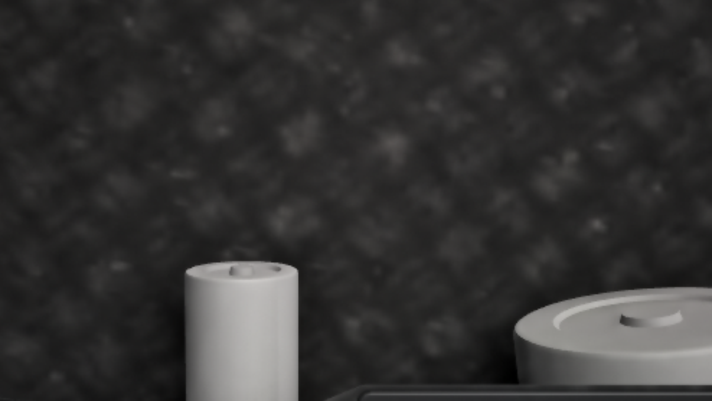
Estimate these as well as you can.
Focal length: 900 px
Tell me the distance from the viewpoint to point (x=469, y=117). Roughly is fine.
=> ~12 centimeters
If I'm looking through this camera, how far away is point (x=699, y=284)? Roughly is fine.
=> ~13 centimeters
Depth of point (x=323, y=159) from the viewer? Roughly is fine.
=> ~12 centimeters
